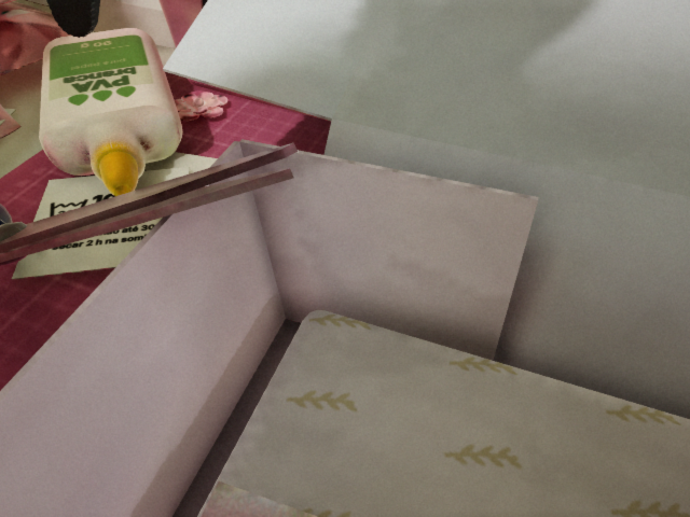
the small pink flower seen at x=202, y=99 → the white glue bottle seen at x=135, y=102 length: 5.6 centimetres
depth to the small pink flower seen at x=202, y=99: 27.9 centimetres
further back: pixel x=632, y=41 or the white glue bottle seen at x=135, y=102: the white glue bottle seen at x=135, y=102
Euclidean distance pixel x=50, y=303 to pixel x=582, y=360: 18.0 centimetres
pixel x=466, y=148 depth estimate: 16.4 centimetres
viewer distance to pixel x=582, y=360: 15.8 centimetres
